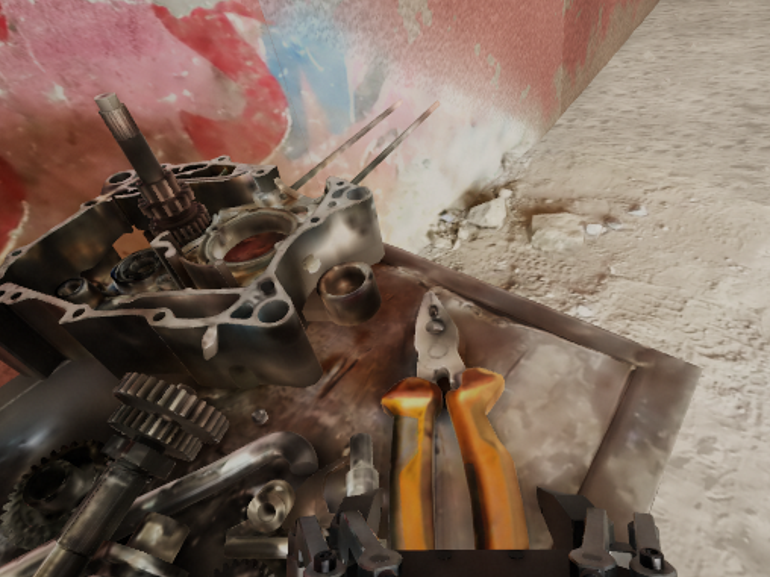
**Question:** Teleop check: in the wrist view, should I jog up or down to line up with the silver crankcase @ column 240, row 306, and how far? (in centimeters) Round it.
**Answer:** 9 centimeters up

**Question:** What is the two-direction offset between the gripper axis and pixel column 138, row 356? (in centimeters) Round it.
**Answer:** 21 centimeters to the left, 6 centimeters up

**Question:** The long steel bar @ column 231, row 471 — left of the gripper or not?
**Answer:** Yes

